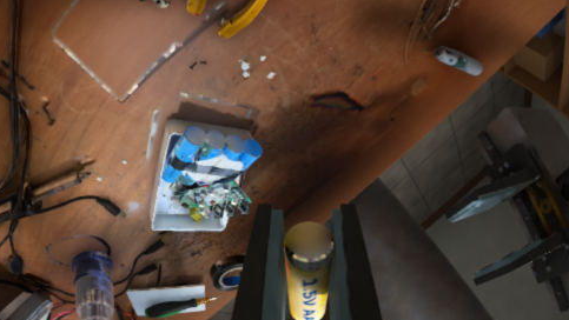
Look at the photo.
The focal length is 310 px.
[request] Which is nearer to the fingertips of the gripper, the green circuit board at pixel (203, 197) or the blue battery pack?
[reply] blue battery pack
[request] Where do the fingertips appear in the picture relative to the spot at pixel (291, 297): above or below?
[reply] above
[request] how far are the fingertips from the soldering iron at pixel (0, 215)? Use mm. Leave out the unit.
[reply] 303
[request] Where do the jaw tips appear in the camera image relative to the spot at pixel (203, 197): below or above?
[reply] below
